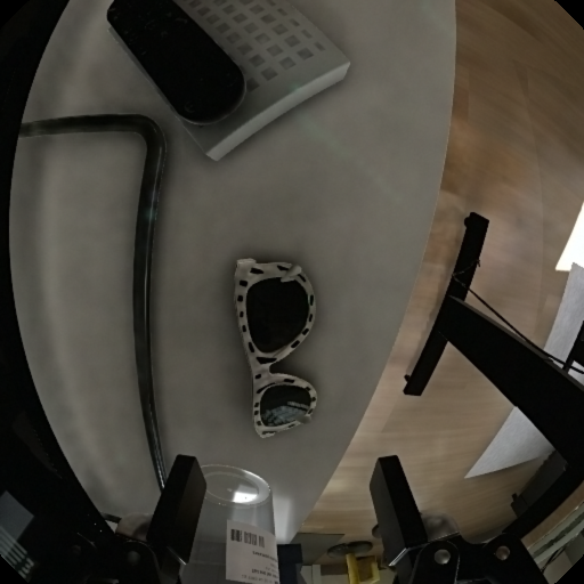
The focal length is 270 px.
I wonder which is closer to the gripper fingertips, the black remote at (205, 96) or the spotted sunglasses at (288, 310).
the spotted sunglasses
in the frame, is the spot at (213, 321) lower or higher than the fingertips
higher
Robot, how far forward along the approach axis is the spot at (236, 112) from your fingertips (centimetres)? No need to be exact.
6 centimetres
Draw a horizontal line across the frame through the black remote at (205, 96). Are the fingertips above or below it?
below
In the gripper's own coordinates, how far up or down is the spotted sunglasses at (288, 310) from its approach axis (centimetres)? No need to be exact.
4 centimetres up
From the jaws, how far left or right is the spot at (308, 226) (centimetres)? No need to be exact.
1 centimetre to the right
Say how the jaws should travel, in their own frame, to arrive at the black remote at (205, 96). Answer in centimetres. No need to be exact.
3 centimetres left, then 14 centimetres up, then 4 centimetres forward
